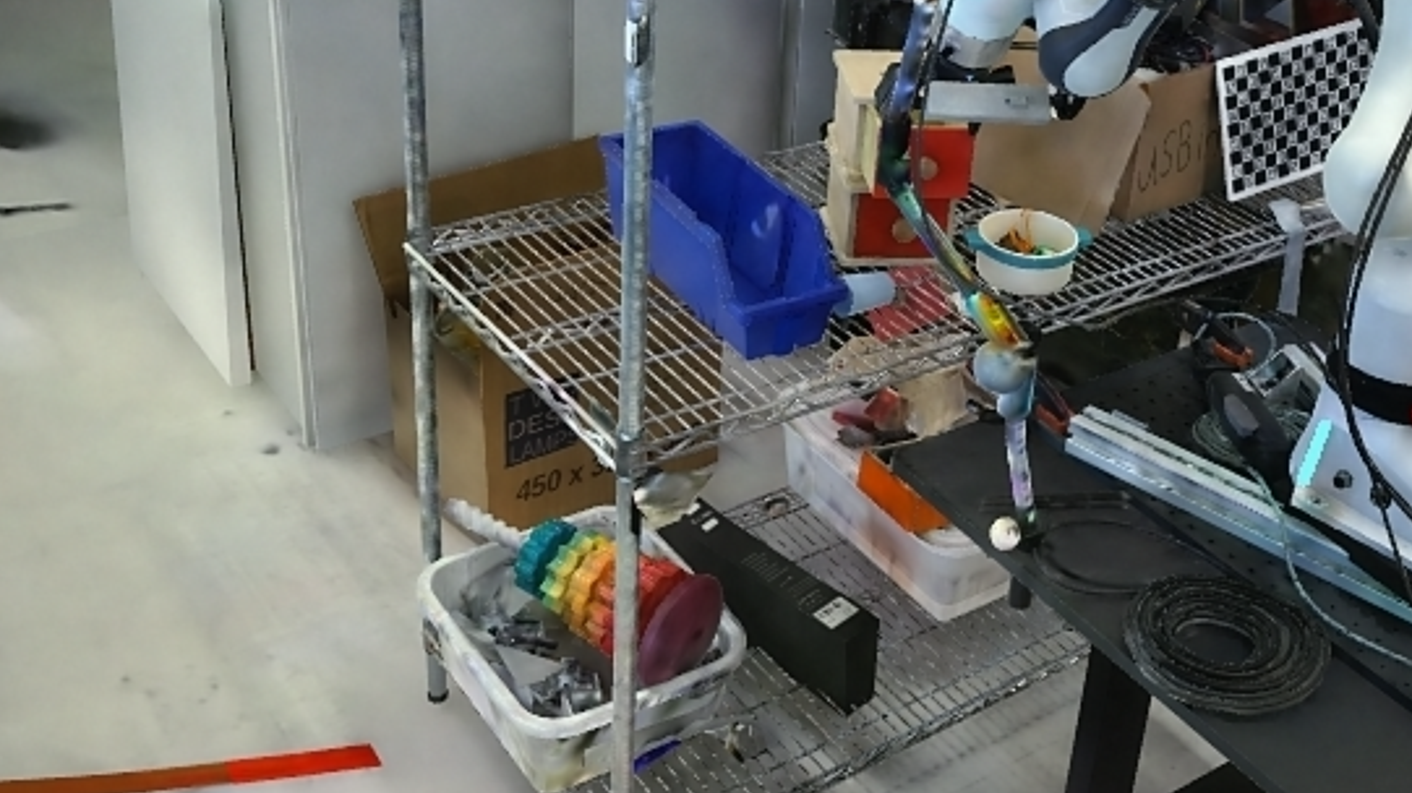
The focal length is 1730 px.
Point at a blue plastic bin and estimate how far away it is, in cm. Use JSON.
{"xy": [750, 236], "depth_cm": 207.2}
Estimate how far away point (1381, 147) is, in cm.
140.9
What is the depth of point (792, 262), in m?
2.005
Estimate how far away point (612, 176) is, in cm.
208.5
